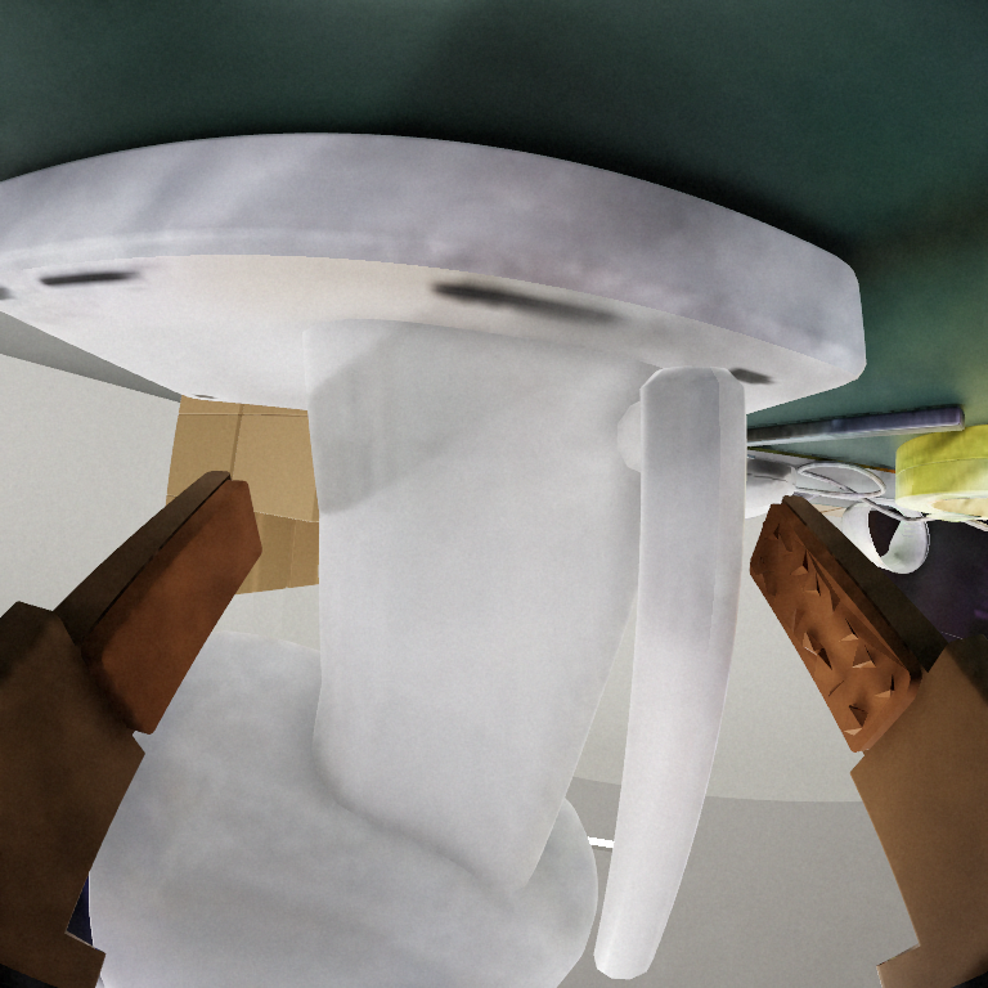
How far does the hand have to reach forward to get level with the light grey cord at pixel (862, 497)?
5.1 inches
How far apart sideways are the gripper tips and the light grey cord at pixel (862, 497), and in what direction?
Right by 7.4 inches
Along the gripper frame's vertical axis, how far is the point at (880, 300) from where the gripper points?
Up by 1.4 inches
Which side of the fingers is the point at (880, 300) on, and how far over?
Right by 2.4 inches
